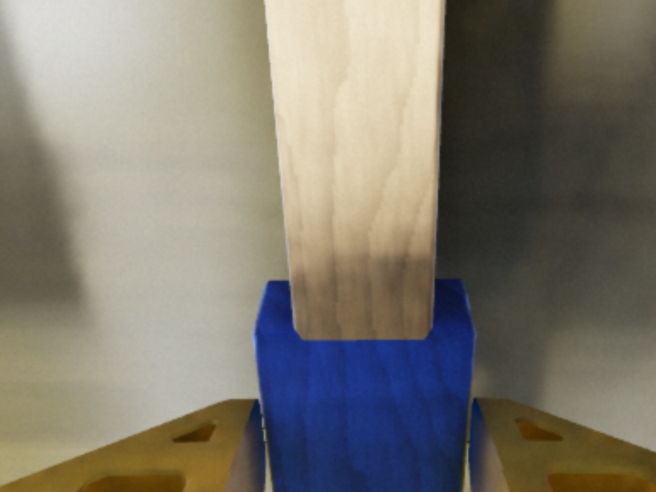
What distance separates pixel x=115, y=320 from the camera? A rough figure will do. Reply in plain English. 13 cm.
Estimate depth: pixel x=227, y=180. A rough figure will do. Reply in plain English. I'd estimate 11 cm.
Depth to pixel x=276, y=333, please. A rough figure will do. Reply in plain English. The camera is 8 cm from pixel x=276, y=333.
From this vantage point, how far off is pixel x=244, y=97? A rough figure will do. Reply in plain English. Roughly 10 cm.
